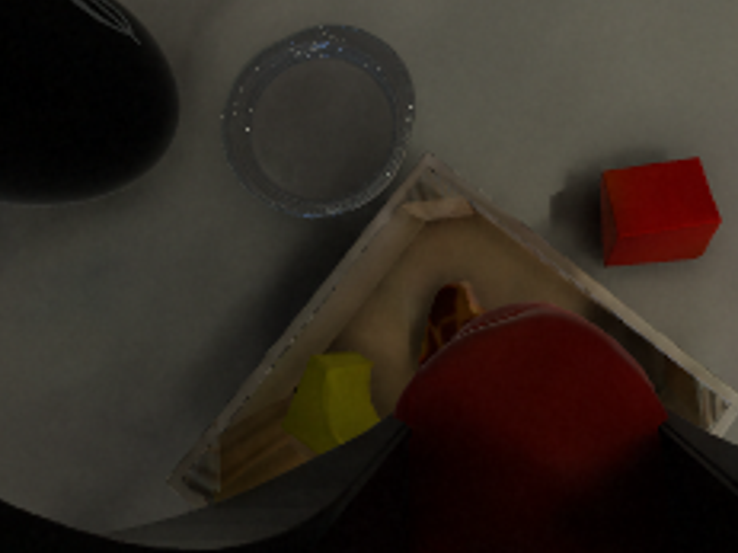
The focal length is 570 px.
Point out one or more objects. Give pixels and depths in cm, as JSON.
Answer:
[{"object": "clear tumbler lid", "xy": [330, 110], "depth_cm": 25.4}, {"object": "red block", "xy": [675, 228], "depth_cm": 18.8}]

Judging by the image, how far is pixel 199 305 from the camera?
28.0 centimetres

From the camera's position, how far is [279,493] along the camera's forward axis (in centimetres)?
7.0

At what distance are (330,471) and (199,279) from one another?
21.4 centimetres

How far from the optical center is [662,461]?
8.5 cm

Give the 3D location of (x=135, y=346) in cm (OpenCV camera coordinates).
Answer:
(-9.3, 2.7, 28.8)

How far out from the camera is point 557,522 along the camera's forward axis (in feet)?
0.28

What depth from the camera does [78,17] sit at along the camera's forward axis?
0.666ft

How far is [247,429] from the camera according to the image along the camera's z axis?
0.23 metres

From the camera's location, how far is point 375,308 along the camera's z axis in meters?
0.25

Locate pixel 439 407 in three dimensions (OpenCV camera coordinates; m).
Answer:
(0.013, 0.021, 0.095)

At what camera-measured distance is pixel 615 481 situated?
85 millimetres
